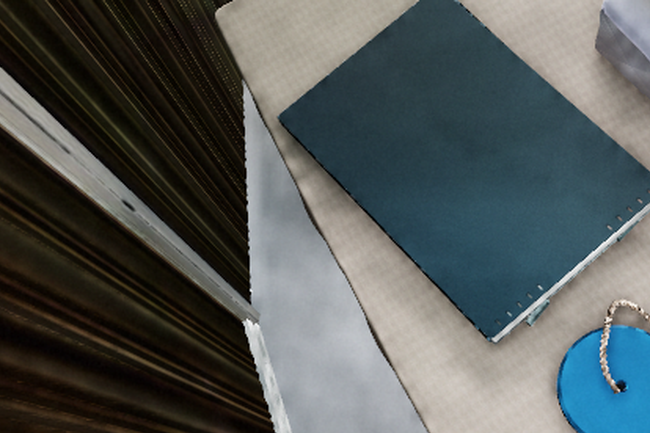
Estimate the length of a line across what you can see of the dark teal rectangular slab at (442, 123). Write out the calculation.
Actual size ≈ 30.1 cm
Endpoints: (365, 43), (582, 269)
Size in pixels = sqrt((582 - 365)^2 + (269 - 43)^2) = 313 px
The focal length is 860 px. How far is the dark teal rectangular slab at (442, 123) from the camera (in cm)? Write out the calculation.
Depth = focal length * actual size / size in pixels = 860 * 30.1 / 313 = 82.7 cm
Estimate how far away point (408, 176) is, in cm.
78.6
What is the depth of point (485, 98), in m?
0.80
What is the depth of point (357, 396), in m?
1.43
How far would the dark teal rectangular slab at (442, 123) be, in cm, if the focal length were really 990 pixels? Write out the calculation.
Depth = focal length * actual size / size in pixels = 990 * 30.1 / 313 = 95.2 cm
